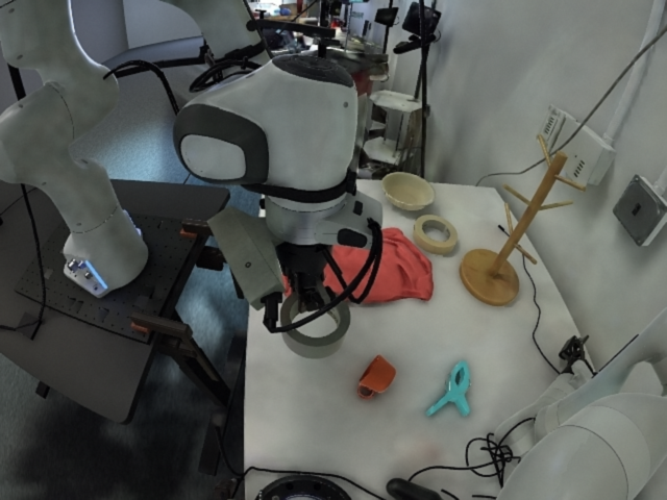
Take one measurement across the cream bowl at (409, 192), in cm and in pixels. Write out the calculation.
Actual size ≈ 15.1 cm
Opposite edges: (382, 178), (431, 203)
Apparent size = √((431 − 382)² + (203 − 178)²) = 55 px
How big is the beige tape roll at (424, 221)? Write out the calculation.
Actual size ≈ 10.7 cm
Opposite edges: (414, 225), (454, 244)
Apparent size = √((454 − 414)² + (244 − 225)²) = 44 px
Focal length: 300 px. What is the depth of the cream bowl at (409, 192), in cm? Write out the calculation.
Depth = focal length × actual size ÷ apparent size = 300 × 15.1 ÷ 55 = 82.4 cm
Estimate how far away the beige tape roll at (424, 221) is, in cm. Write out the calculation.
Depth = focal length × actual size ÷ apparent size = 300 × 10.7 ÷ 44 = 73.0 cm
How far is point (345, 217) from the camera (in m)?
0.31
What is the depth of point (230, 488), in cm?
32.2
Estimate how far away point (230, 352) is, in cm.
123.9
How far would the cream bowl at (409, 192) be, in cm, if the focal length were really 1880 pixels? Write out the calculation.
Depth = focal length × actual size ÷ apparent size = 1880 × 15.1 ÷ 55 = 516.1 cm
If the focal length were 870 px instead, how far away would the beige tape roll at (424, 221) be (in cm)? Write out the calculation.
Depth = focal length × actual size ÷ apparent size = 870 × 10.7 ÷ 44 = 211.6 cm
